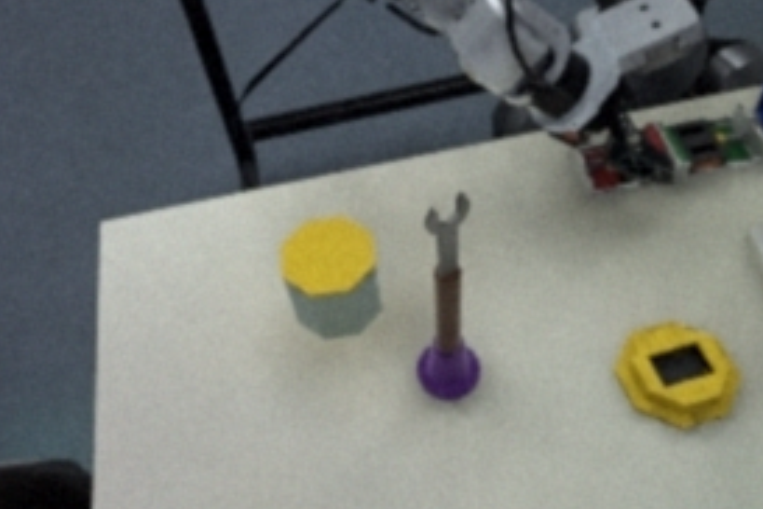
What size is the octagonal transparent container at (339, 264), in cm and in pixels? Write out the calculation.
Physical size ≈ 9.0 cm
Opposite edges: (322, 218), (339, 337)
Apparent size = sqrt((339 - 322)^2 + (337 - 218)^2) = 120 px
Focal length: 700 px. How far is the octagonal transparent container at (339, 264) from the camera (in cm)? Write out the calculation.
Depth = focal length * physical size / apparent size = 700 * 9.0 / 120 = 52.5 cm
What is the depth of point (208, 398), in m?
0.528
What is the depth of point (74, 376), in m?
1.534
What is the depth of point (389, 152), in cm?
179.4
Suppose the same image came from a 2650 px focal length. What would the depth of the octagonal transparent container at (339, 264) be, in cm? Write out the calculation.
Depth = focal length * physical size / apparent size = 2650 * 9.0 / 120 = 198.8 cm
